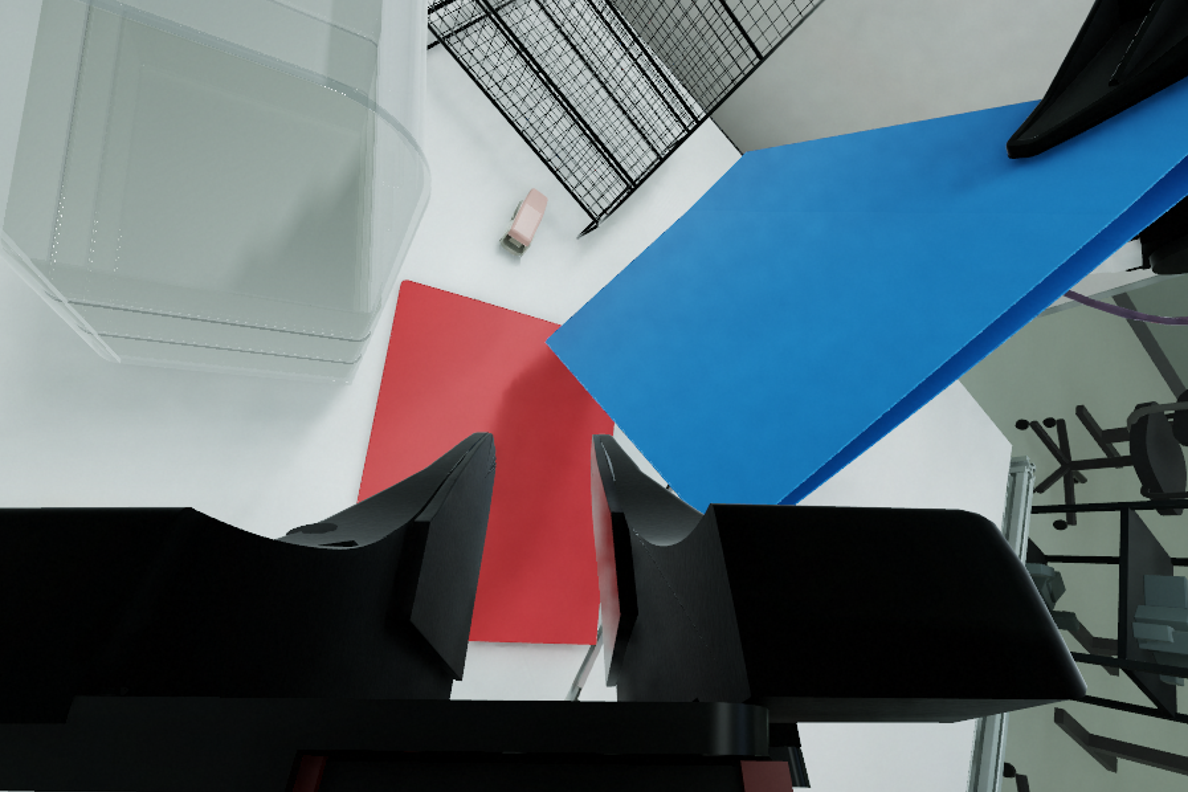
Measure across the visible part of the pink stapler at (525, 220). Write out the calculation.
Actual span ≈ 6.8 cm
Edge pixels: (510, 252), (540, 192)
Span in the image = √((540 − 510)² + (252 − 192)²) = 67 px
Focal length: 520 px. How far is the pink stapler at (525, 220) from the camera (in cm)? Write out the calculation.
Depth = focal length × actual span ÷ span in the image = 520 × 6.8 ÷ 67 = 52.8 cm
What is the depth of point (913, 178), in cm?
25.4
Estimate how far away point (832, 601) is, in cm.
3.3
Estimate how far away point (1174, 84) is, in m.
0.184
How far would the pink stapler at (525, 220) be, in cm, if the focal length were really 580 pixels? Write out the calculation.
Depth = focal length × actual span ÷ span in the image = 580 × 6.8 ÷ 67 = 58.9 cm
